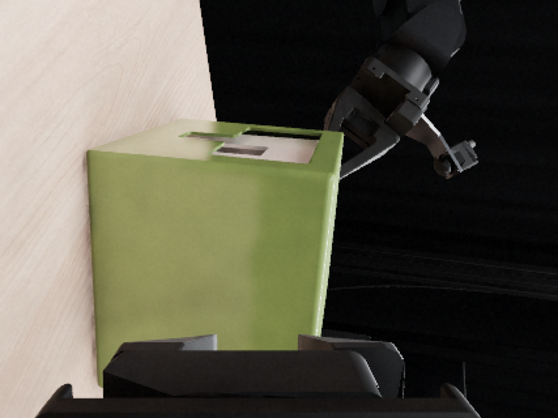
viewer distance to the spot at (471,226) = 181 cm
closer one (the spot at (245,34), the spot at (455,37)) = the spot at (455,37)
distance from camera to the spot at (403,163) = 174 cm
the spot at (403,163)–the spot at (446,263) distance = 38 cm
